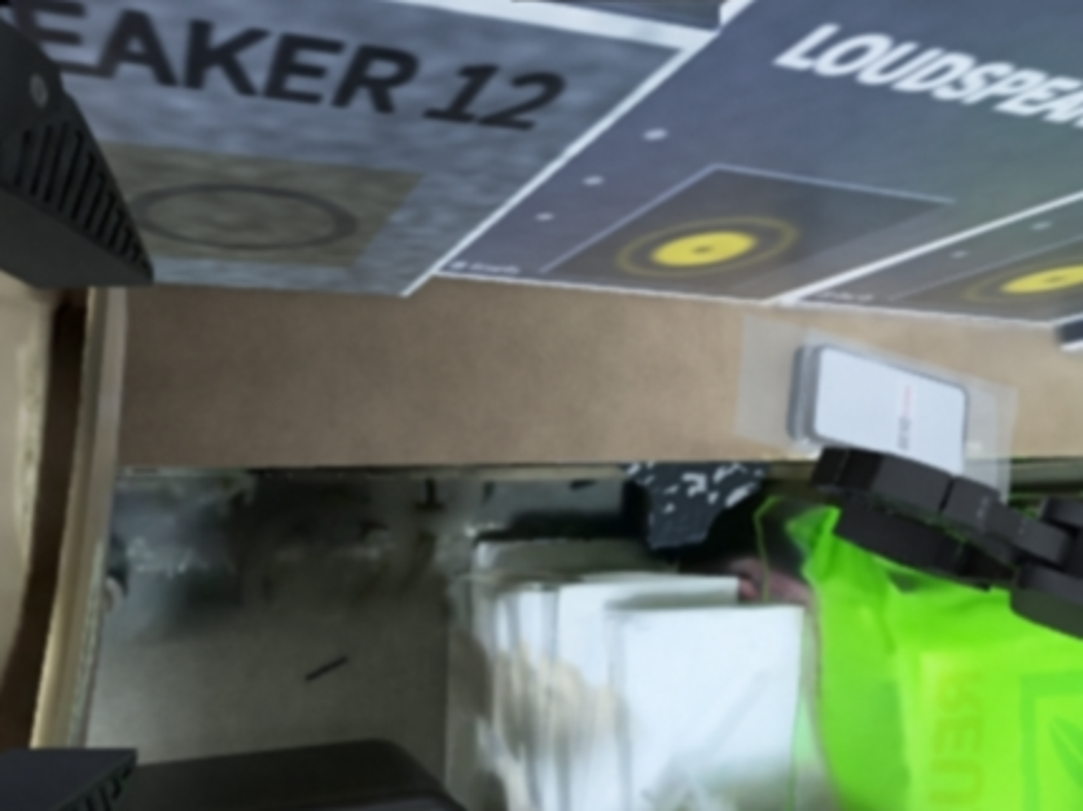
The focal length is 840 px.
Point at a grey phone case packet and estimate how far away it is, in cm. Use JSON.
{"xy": [771, 343], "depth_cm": 67.4}
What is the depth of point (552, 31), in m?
0.25
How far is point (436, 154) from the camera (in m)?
0.34
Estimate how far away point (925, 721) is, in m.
0.84
